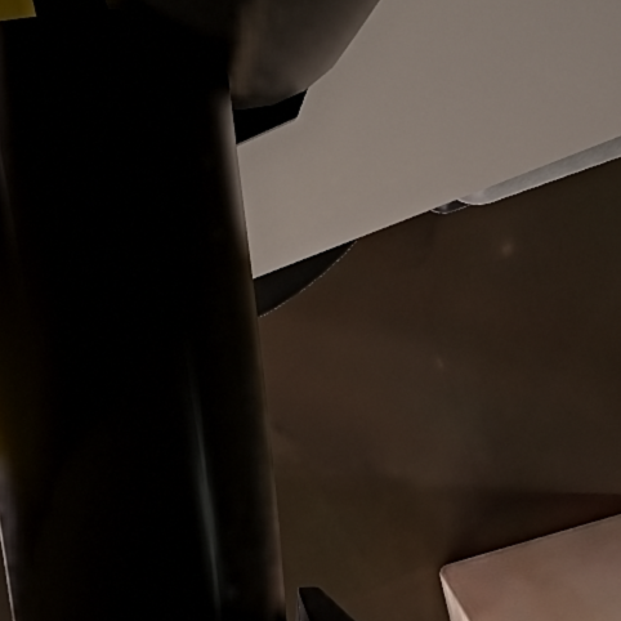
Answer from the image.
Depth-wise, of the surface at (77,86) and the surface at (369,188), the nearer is the surface at (77,86).
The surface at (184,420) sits 7.5 centimetres from the camera.
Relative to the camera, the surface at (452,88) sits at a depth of 15.3 centimetres.
